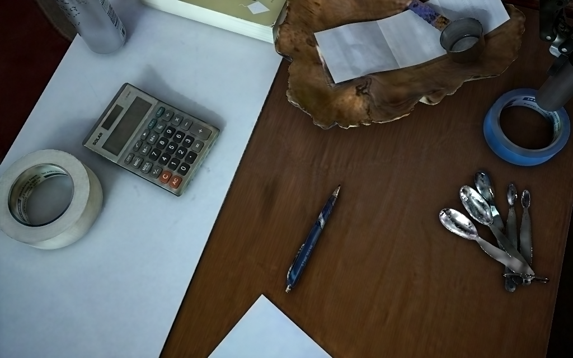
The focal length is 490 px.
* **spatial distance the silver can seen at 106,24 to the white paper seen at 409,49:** 39.6 centimeters
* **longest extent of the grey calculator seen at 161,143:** 14.4 centimeters
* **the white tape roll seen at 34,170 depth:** 59.7 centimeters
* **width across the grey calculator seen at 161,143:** 10.1 centimeters
